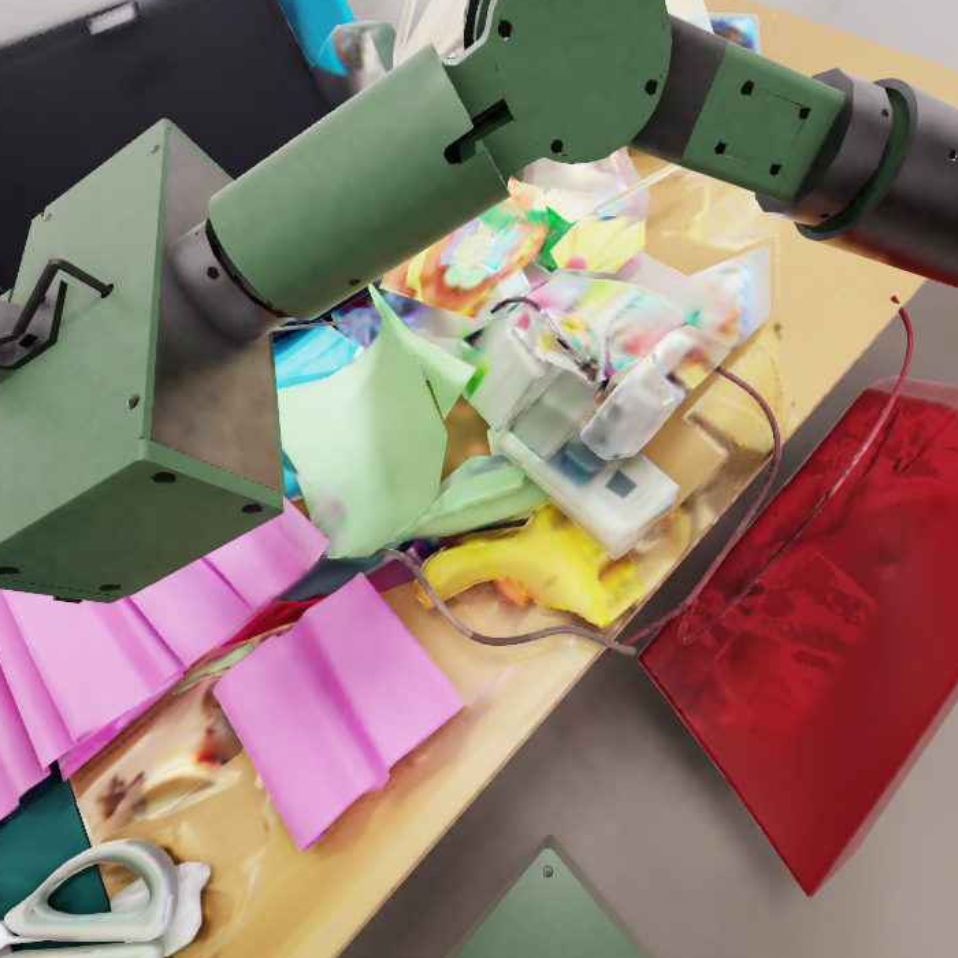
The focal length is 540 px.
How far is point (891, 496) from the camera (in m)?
0.879
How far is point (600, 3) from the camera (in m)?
0.140
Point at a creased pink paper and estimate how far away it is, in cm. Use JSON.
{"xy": [359, 705], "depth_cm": 32.5}
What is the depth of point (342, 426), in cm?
41.5
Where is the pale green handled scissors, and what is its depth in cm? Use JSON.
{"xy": [36, 912], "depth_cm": 28.8}
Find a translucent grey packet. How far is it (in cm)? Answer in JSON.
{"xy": [676, 349], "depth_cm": 40.2}
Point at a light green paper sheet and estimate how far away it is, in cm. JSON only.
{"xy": [394, 438], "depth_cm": 39.7}
